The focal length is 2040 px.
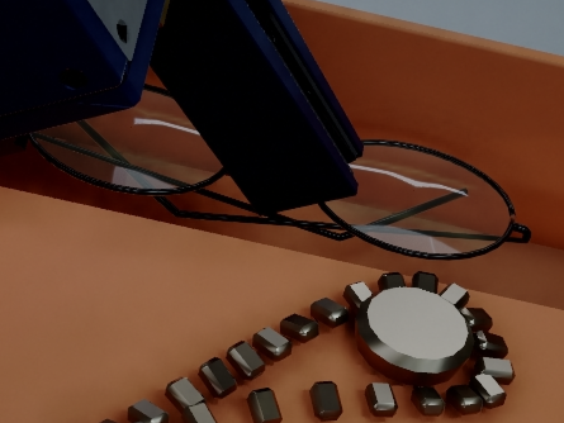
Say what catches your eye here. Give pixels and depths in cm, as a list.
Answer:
- grey metal bracelet (426, 329): 42.9 cm

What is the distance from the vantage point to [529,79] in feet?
1.726

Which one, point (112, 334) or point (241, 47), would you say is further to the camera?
point (241, 47)

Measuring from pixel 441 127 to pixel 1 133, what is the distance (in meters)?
0.179

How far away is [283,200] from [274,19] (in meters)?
0.050

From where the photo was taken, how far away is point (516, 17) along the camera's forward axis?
651 mm

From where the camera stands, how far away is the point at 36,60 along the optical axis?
0.373 metres

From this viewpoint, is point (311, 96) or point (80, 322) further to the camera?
point (311, 96)

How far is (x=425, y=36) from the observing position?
52.1 cm

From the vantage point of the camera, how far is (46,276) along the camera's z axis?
431 mm

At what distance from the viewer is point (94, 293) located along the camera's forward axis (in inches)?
16.93

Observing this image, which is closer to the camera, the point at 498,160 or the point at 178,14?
the point at 178,14

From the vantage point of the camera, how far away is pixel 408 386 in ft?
1.403

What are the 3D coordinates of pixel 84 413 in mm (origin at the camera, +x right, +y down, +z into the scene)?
(-39, 40, 407)

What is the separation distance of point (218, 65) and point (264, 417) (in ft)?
0.305

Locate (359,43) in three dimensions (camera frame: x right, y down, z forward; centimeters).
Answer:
(2.0, -4.3, 52.5)

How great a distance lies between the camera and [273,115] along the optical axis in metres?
0.474

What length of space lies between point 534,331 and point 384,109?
11.1 centimetres
